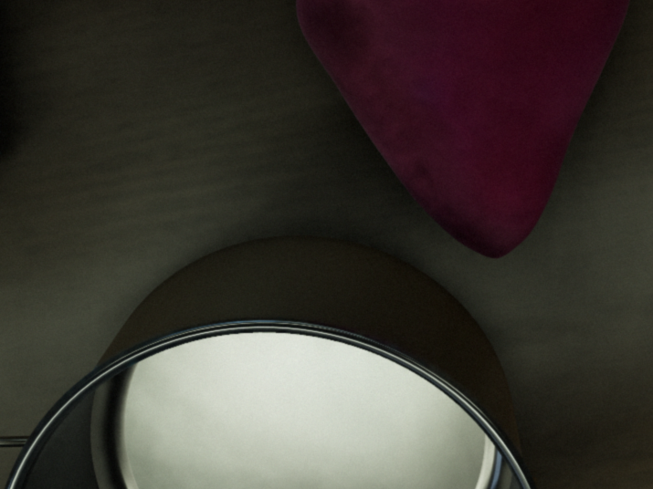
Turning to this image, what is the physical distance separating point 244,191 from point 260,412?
1.91 inches

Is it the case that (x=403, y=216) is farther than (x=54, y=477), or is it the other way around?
(x=403, y=216)

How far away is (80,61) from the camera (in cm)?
27.7

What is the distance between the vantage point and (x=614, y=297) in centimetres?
28.2

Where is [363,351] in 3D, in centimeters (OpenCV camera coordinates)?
(0.8, 2.3, 28.8)

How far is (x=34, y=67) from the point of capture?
278 mm

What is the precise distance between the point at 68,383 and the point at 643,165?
0.129m

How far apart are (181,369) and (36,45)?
7.3 centimetres

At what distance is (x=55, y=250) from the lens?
11.33 inches

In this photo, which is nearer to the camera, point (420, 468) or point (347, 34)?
point (347, 34)

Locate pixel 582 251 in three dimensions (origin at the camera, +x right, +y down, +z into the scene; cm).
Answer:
(5.3, 0.1, 28.0)

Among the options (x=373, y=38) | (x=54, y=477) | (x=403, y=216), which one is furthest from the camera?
(x=403, y=216)

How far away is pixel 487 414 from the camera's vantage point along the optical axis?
22.1cm

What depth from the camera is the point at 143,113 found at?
279mm

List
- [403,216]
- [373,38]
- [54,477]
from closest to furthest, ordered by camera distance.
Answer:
1. [373,38]
2. [54,477]
3. [403,216]

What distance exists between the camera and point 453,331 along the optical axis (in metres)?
0.258

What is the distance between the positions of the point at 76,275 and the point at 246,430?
0.159 ft

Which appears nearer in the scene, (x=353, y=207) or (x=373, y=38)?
(x=373, y=38)

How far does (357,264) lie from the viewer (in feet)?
0.874

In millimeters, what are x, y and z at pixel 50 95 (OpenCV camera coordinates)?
(-55, -30, 280)

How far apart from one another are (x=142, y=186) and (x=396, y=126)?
0.067m

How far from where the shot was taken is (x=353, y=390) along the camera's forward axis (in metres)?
0.291
